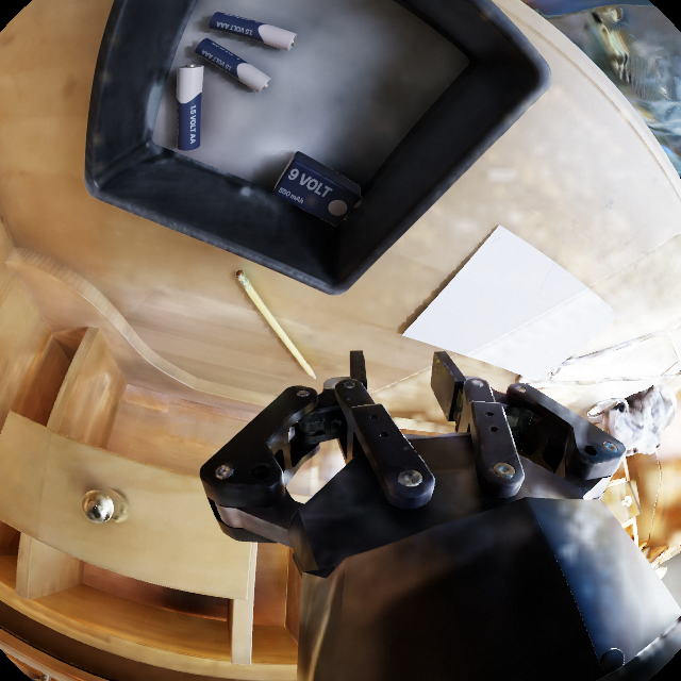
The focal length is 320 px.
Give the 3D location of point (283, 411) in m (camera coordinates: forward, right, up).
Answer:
(0.106, -0.020, -0.024)

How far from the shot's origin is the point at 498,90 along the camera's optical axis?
96 millimetres

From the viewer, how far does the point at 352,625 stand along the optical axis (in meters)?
0.032

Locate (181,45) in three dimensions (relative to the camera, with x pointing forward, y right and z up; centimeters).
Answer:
(9.8, -8.3, 15.3)

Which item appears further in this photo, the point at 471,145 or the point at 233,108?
the point at 233,108

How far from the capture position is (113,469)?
159 mm

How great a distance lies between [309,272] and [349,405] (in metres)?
0.097

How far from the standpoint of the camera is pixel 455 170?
11.9cm

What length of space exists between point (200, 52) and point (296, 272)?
5.35 inches

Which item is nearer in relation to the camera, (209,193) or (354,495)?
(354,495)

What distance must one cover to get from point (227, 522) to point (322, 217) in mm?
163

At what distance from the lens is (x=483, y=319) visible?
270 mm

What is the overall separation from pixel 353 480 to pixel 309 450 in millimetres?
44

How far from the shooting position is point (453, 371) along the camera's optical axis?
14.0 centimetres

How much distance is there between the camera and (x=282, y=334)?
29.6cm

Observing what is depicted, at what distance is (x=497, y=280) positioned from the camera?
0.759 feet

